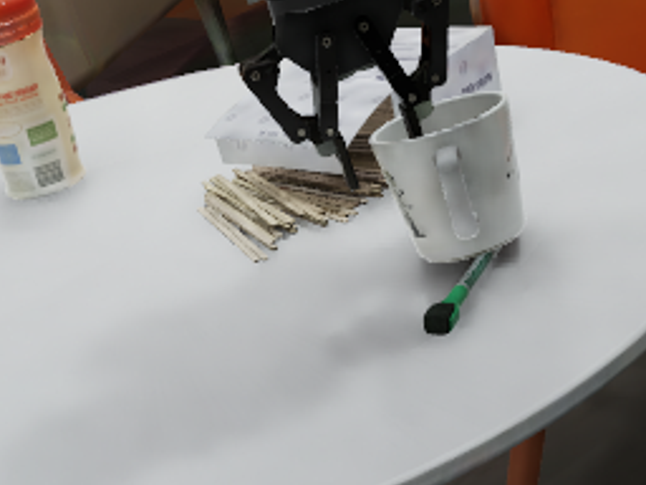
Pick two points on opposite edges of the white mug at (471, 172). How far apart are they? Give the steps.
True size ≈ 8.3 cm
Edges: (396, 203), (516, 155)
Apparent size = √((516 − 396)² + (203 − 155)²) = 129 px
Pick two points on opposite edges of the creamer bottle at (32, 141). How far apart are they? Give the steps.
True size ≈ 13.3 cm
Edges: (5, 45), (48, 194)
Apparent size = √((48 − 5)² + (194 − 45)²) = 155 px
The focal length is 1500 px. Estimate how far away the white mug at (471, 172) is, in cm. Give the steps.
Depth = focal length × true size ÷ apparent size = 1500 × 8.3 ÷ 129 = 96.5 cm
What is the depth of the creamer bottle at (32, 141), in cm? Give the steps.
Depth = focal length × true size ÷ apparent size = 1500 × 13.3 ÷ 155 = 128.7 cm
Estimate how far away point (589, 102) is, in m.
1.216
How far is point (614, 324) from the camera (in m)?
0.890
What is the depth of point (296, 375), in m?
0.931
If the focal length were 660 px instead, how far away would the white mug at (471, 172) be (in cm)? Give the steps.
Depth = focal length × true size ÷ apparent size = 660 × 8.3 ÷ 129 = 42.5 cm
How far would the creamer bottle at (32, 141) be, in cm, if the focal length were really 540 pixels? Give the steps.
Depth = focal length × true size ÷ apparent size = 540 × 13.3 ÷ 155 = 46.3 cm
